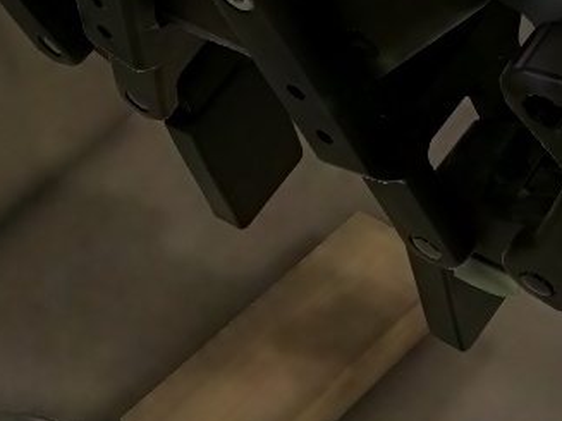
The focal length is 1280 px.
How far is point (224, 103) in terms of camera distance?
0.756 ft

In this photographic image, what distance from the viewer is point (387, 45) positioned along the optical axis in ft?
0.516

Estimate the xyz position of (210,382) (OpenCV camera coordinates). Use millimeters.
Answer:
(-14, 34, 253)

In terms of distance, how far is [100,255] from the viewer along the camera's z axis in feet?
0.990

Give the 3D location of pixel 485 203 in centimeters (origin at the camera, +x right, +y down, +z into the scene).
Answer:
(2.8, -0.1, 18.8)

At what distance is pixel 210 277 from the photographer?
11.64 inches

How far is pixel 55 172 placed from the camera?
12.61 inches

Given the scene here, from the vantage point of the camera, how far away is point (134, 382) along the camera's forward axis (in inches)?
10.84

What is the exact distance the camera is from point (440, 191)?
18.4 cm

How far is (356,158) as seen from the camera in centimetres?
17.3

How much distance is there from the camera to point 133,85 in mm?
215
